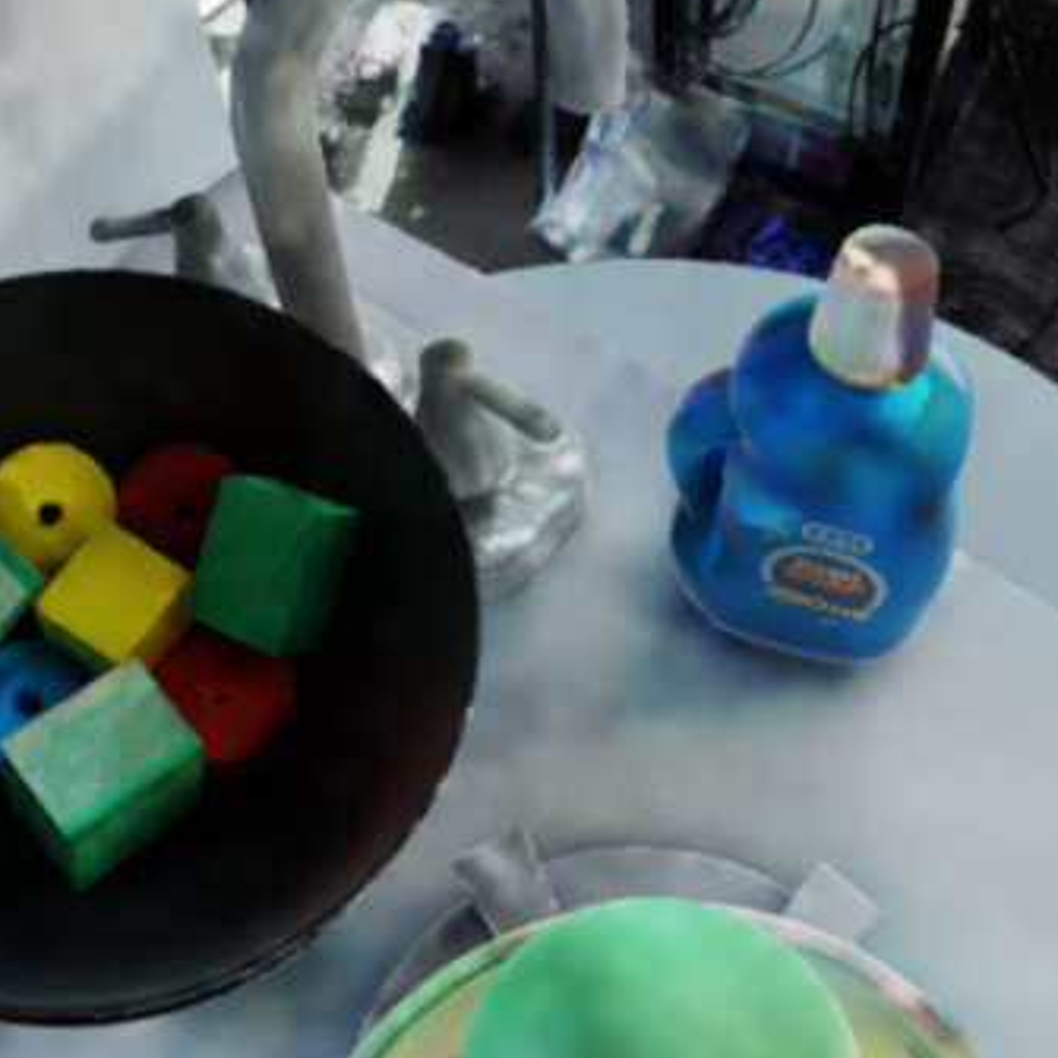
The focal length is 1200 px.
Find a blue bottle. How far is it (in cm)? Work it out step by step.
Location: (762, 462)
Endpoints: (666, 437), (962, 511)
Size in pixels = √((962 - 666)² + (511 - 437)²) = 305 px
Actual size ≈ 6.9 cm
Depth = focal length × actual size / size in pixels = 1200 × 6.9 / 305 = 27.1 cm
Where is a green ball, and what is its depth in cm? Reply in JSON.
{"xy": [645, 1050], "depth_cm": 14.5}
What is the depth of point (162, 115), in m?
0.37
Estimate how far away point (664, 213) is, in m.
1.95
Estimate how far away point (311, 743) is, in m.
0.28
